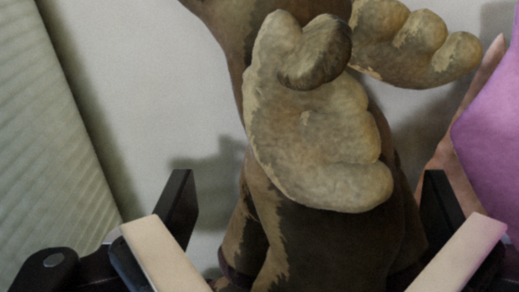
Check the distance from my fingertips to the point at x=445, y=139. Roughly is fine. Reply in plain English. Around 7 cm to the point at x=445, y=139.
Check the distance from my fingertips to the point at x=83, y=209. Roughly is fine. Reply in plain English. Around 11 cm to the point at x=83, y=209.
Check the distance from my fingertips to the point at x=99, y=245. Roughly is fine. Reply in plain English. Around 11 cm to the point at x=99, y=245.
